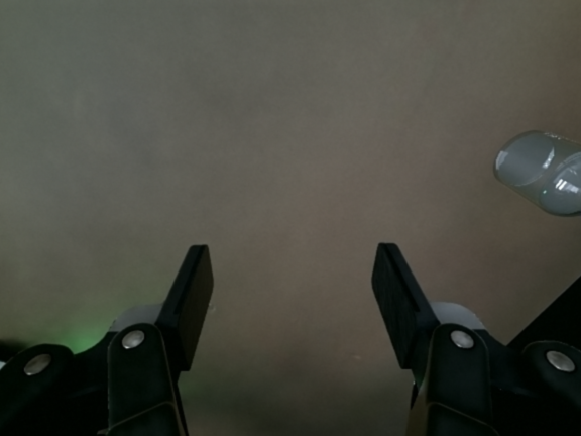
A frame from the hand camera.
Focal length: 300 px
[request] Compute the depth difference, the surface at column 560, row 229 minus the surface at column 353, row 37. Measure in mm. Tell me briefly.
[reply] 99 mm behind.
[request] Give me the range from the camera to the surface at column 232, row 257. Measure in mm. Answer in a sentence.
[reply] That's 336 mm.
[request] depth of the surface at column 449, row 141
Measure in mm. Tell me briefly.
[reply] Looks like 278 mm.
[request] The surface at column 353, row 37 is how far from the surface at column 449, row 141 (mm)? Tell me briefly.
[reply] ~127 mm
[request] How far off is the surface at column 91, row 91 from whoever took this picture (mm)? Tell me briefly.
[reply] Around 245 mm.
